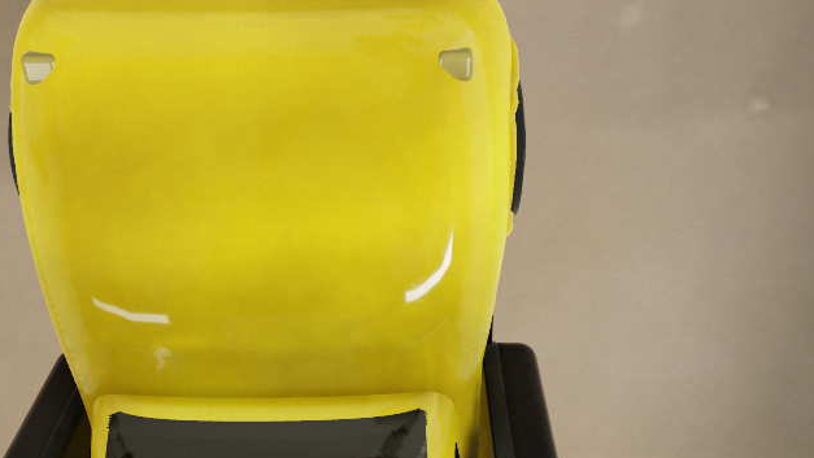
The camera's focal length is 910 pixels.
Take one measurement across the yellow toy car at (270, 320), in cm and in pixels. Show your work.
Actual size ≈ 3.9 cm
Edge pixels: (51, 320), (493, 320)
Size in pixels = 493 − 51 = 442 px
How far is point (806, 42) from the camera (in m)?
0.214
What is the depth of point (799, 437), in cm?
27.6
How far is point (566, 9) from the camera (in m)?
0.211
